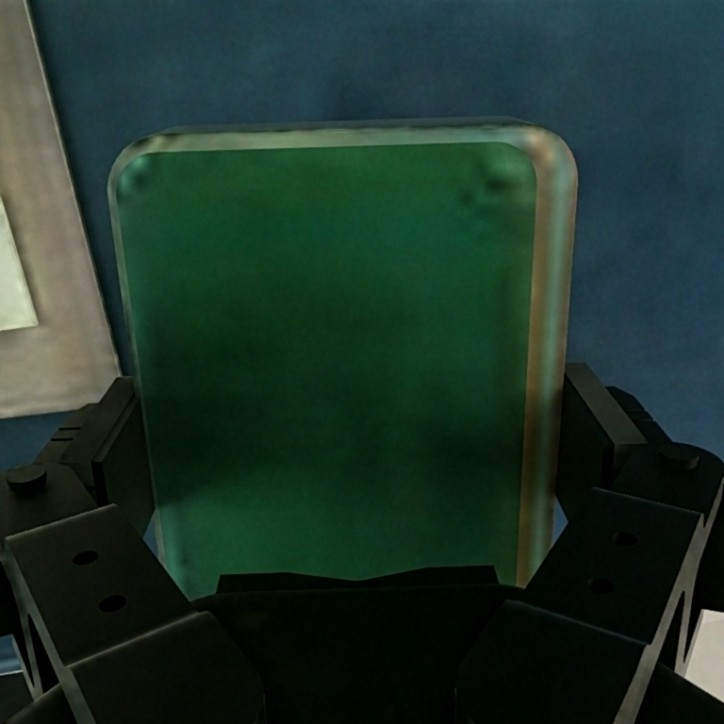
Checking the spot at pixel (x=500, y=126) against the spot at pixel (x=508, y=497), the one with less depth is the spot at pixel (x=500, y=126).
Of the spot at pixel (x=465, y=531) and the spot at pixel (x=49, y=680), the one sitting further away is the spot at pixel (x=465, y=531).
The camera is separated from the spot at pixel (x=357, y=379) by 135 mm.
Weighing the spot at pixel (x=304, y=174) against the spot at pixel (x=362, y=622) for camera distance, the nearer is the spot at pixel (x=362, y=622).
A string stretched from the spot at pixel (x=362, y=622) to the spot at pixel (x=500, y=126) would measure 78 mm.
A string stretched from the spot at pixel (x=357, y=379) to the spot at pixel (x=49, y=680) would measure 66 mm.
